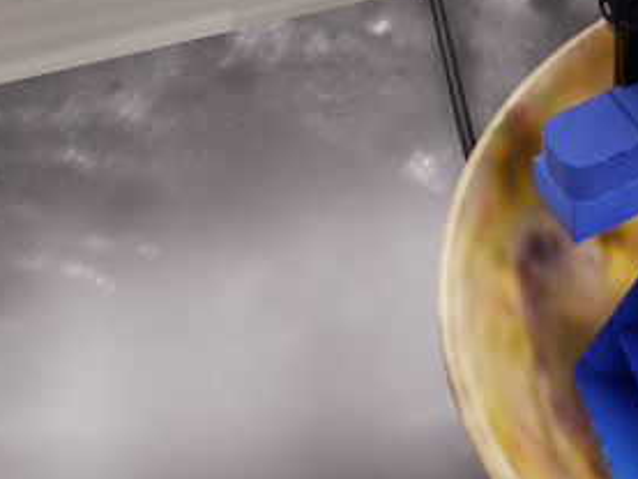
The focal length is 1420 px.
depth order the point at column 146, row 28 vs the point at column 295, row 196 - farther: point at column 146, row 28
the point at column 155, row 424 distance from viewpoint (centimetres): 60.7
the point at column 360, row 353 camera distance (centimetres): 61.2
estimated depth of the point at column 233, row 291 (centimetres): 64.6
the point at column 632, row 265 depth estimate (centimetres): 59.5
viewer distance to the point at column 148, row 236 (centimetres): 67.6
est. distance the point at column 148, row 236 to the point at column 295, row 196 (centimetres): 7.2
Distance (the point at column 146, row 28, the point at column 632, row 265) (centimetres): 175.4
